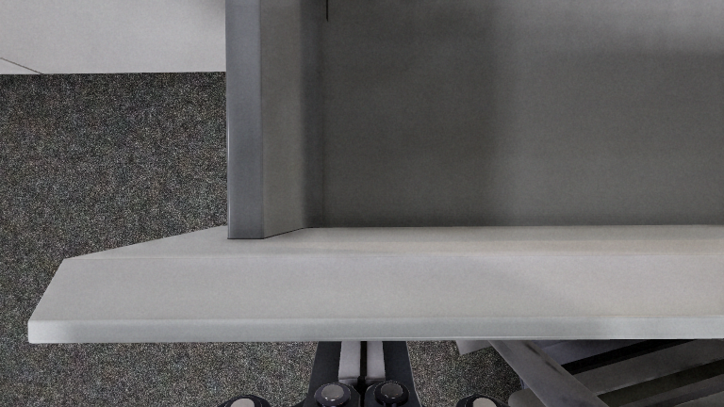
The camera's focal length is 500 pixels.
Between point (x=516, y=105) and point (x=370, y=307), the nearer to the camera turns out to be point (x=370, y=307).
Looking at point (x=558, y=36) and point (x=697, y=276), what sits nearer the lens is point (x=697, y=276).
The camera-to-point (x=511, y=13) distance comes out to 25 cm.
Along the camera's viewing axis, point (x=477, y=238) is 18 cm out.
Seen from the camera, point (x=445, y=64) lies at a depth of 25 cm.
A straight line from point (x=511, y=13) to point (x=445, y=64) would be 4 cm long.
